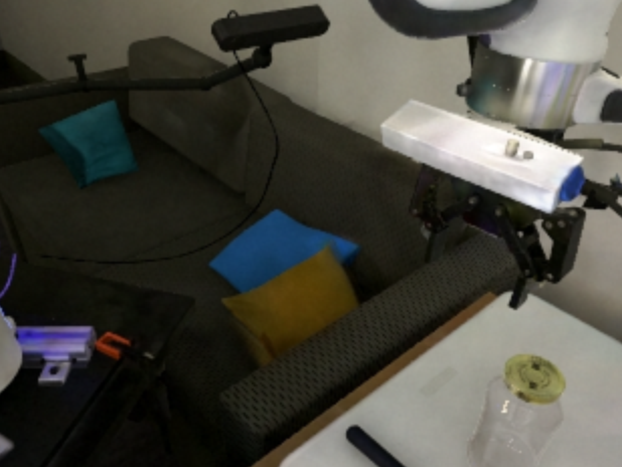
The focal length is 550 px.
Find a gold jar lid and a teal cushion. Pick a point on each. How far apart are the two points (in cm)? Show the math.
Gold jar lid: pixel (530, 369), depth ≈ 62.3 cm
Teal cushion: pixel (83, 153), depth ≈ 173.3 cm
Offset in the image plane ≈ 106.1 cm
Depth offset = 173.3 - 62.3 = 111.0 cm
Distance = √(offset in the image plane² + depth offset²) = √(106.1² + 111.0²) = 153.6 cm
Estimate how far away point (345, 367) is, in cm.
92.1
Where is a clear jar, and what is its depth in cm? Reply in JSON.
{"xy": [500, 465], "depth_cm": 65.9}
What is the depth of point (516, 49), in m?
0.371
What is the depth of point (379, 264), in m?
1.272
